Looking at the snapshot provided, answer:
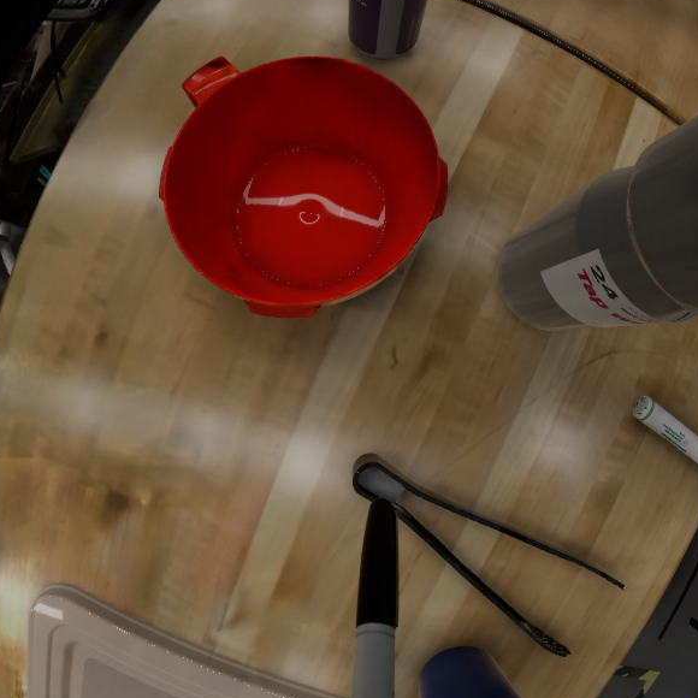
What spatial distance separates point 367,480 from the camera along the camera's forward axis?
27.9 centimetres

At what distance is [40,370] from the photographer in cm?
29.7

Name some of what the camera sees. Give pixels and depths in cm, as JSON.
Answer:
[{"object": "blue cup", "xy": [462, 686], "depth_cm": 23.8}, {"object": "grey bottle", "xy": [672, 256], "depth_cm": 12.1}, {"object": "whiteboard marker", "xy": [654, 410], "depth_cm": 27.7}]

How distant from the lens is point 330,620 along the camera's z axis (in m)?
0.294

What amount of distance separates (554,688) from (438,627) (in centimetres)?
13.5

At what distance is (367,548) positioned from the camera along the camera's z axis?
13.8cm

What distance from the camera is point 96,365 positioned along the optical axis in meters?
0.297

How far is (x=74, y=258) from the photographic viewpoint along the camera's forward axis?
29.7 cm

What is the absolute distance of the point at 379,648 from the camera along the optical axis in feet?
0.356

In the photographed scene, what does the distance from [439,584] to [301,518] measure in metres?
0.109

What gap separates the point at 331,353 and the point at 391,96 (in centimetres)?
15.7

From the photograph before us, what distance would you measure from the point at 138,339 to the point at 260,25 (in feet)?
0.815

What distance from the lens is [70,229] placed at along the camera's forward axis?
0.298 m

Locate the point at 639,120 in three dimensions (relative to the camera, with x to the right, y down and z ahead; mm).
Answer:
(223, -194, 298)

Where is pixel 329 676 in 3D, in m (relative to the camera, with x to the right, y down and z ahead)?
(-0.021, 0.245, 0.293)
